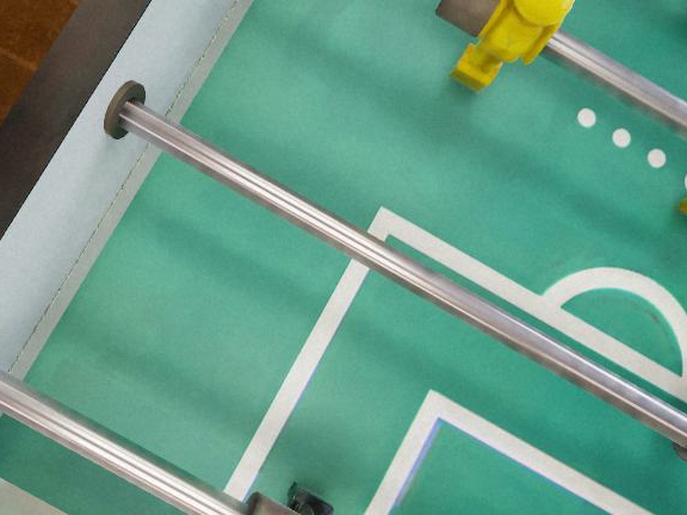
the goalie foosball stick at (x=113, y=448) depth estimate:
223 millimeters
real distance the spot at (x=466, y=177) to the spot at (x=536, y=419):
170 millimeters
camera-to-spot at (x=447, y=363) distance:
337 millimeters
